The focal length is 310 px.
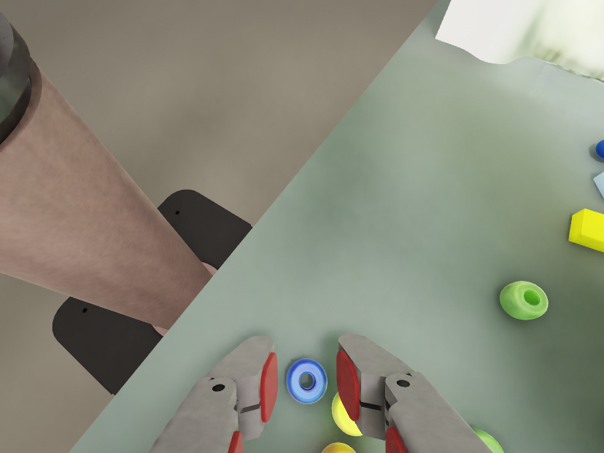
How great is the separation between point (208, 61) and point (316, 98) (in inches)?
22.25

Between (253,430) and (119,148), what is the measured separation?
1.359 meters

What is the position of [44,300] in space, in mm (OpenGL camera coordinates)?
(-835, -237, -960)

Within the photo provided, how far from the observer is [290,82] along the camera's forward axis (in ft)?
4.632

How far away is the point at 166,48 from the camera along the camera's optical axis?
1496 millimetres

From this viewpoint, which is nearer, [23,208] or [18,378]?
[23,208]

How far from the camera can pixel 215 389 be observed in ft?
0.467

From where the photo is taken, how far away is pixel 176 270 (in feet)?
1.514

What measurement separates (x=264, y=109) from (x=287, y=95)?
0.420ft

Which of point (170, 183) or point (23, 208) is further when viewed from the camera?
point (170, 183)

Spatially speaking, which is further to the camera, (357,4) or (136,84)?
(357,4)

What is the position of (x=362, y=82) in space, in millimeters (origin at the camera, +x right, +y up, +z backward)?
(268, 656, -1419)

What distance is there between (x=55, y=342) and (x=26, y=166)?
38.74 inches

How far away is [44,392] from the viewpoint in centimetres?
85.1

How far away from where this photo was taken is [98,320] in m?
0.710

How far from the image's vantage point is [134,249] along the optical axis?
346mm

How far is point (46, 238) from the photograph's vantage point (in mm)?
245
